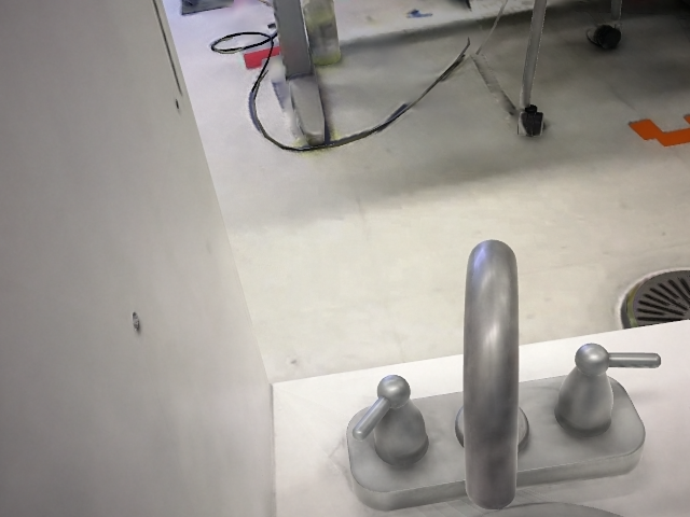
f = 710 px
Q: I want to know how far the grey faucet spout near x=486, y=387 is from the camera. In centimeters, please. No need to be exact. Say it as you would aloud.
A: twenty-four centimetres
Q: For this image, determine the depth of the faucet handle near x=389, y=409. In centimeters, please. No need to be exact. Say it as you would aloud.
A: thirty-six centimetres
Q: Which is farther out, point x=95, y=463 or point x=643, y=388?
A: point x=643, y=388
Q: Could you tell me how far apart the grey faucet spout near x=486, y=387 and the faucet handle near x=389, y=409 really are? In centimeters, please. No need to be exact. Say it as you would aloud.
A: twelve centimetres
Q: At what distance from the camera does point x=663, y=422 appear? In centimeters, please. No need to be exact. Say it as you would aloud.
A: thirty-nine centimetres
Q: Would you say point x=41, y=7 is behind point x=165, y=108, depth-wise, from the camera's view?
A: no
